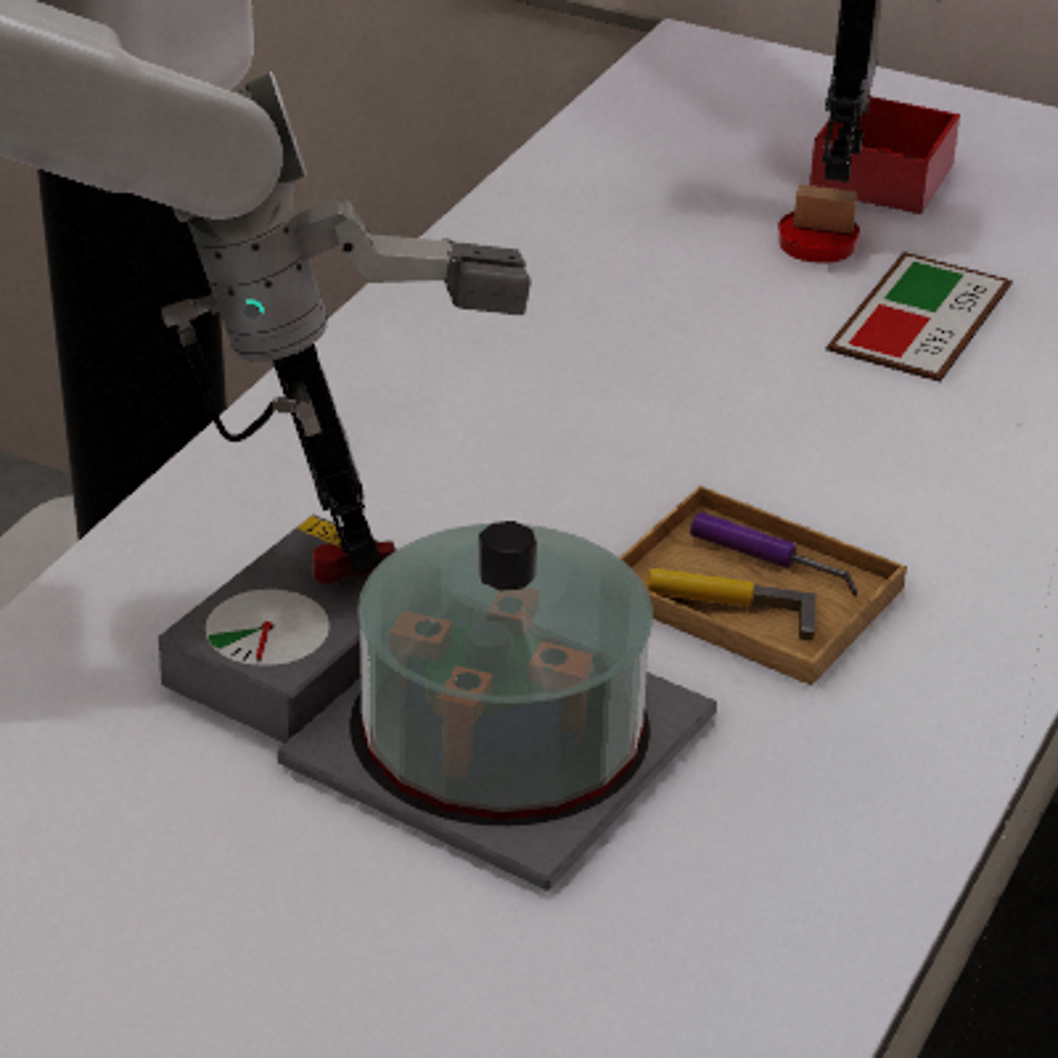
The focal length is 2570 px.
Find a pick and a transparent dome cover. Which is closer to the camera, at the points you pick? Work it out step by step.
Pick: at (741, 540), depth: about 161.0 cm
Transparent dome cover: at (506, 702), depth: about 135.5 cm
Depths: 135.5 < 161.0
Closer: transparent dome cover
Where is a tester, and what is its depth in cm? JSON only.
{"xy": [286, 678], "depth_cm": 145.8}
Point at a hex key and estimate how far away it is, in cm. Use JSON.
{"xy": [686, 583], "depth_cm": 156.7}
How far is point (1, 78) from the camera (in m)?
1.32
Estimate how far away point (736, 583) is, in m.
1.57
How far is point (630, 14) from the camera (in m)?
2.31
